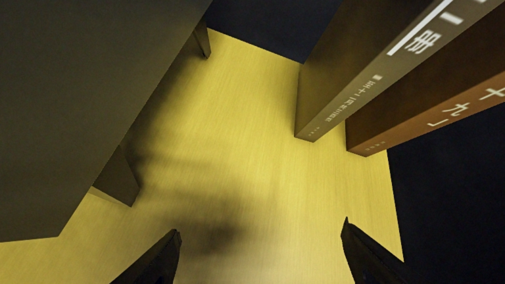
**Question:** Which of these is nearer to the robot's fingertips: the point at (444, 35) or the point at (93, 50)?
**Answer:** point at (93, 50)

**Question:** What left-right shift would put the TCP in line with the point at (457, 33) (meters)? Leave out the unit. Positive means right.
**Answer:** 0.147

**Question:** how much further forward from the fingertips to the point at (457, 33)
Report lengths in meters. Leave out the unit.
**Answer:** 0.089

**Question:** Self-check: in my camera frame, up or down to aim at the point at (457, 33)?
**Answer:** up

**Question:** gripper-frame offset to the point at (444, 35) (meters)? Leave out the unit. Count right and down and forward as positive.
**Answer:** 0.140, -0.102, 0.091

